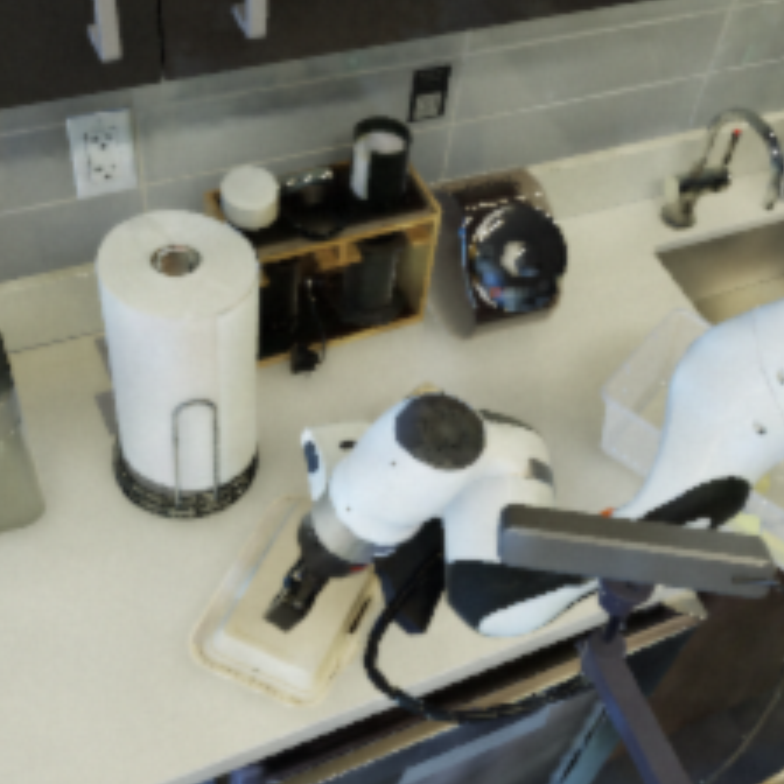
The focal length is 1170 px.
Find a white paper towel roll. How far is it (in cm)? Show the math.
Pixel: (155, 323)
Endpoints: (109, 348), (255, 348)
Size in the image = 255 - 109 = 146 px
Actual size: about 14.1 cm
Depth = focal length * actual size / size in the image = 1170 * 14.1 / 146 = 113.0 cm
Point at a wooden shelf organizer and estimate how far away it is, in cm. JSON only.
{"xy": [407, 215], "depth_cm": 139.3}
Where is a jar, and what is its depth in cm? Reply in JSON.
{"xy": [446, 299], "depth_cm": 148.4}
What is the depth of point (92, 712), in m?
1.185
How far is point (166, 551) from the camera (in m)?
1.303
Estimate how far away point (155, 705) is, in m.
1.199
